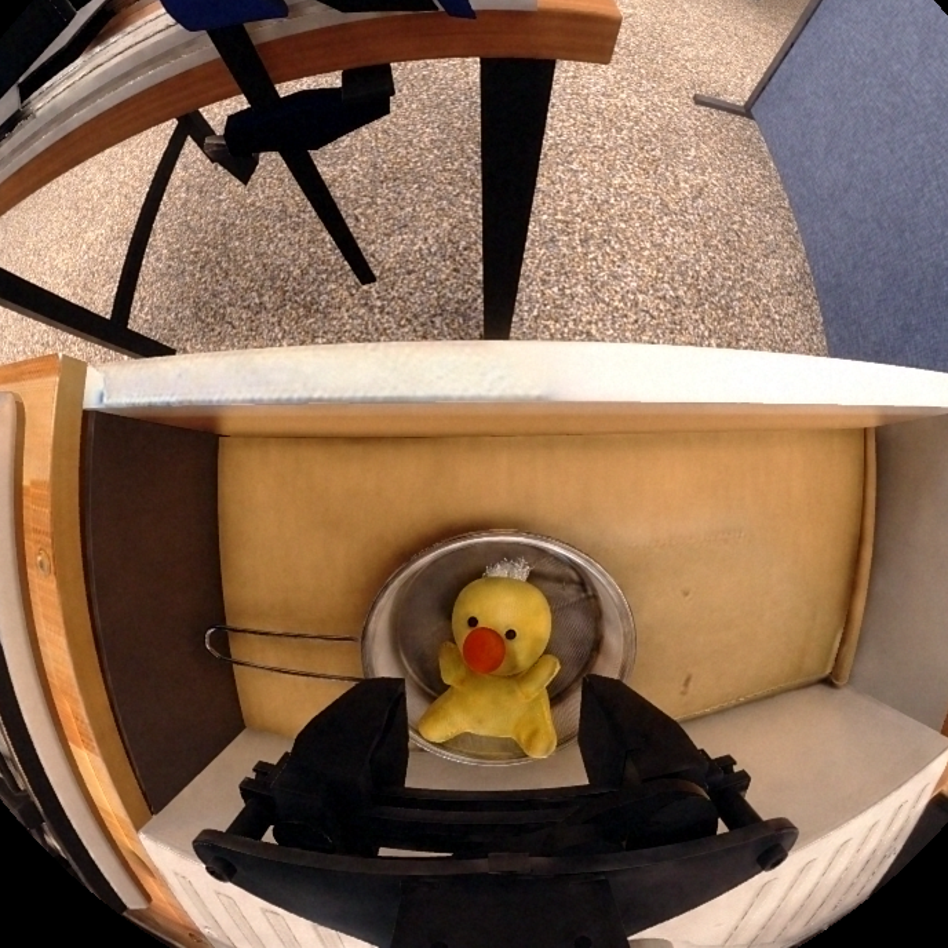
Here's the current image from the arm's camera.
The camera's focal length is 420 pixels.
[INFO] the yellow stuffed duck @ (499,606) offset from fingertips along pointing direction: 3.4 centimetres
[INFO] closest to claw, the spot at pixel (815,567) or the spot at pixel (458,553): the spot at pixel (458,553)
[INFO] Euclidean distance to the spot at pixel (697,492) from fingertips: 12.1 centimetres
[INFO] wrist-cam gripper alignment to the yellow stuffed duck @ (499,606): 0.3 centimetres right and 2.2 centimetres up
